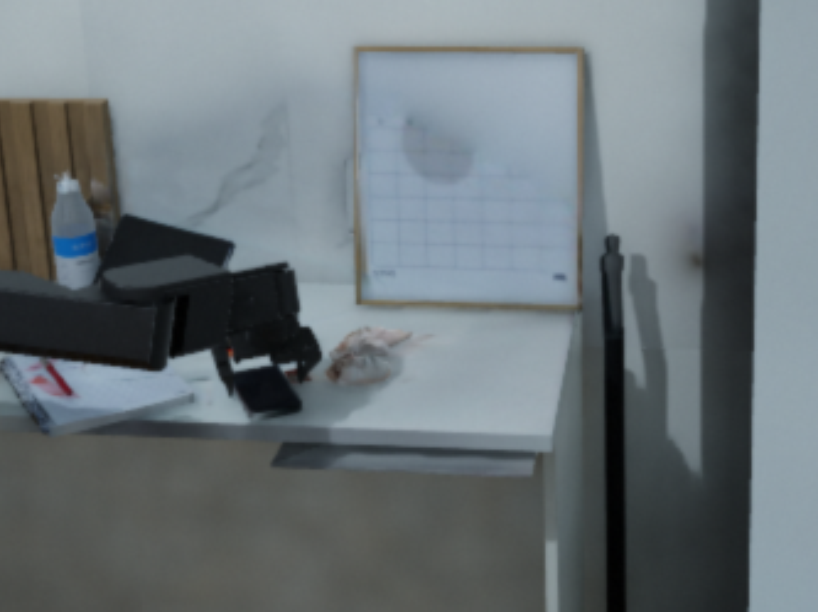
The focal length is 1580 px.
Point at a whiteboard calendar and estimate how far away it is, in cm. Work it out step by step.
Position in the image: (463, 178)
Edge pixels: (469, 46), (469, 306)
Apparent span = 306 - 46 = 260 px
Real span ≈ 41.9 cm
Depth = focal length · real span / apparent span = 1580 · 41.9 / 260 = 254.6 cm
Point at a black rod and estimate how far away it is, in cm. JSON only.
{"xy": [617, 529], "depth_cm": 259.7}
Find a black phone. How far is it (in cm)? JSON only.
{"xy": [268, 384], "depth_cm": 227.1}
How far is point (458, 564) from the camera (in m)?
2.792
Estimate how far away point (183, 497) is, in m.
2.822
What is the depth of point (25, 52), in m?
2.616
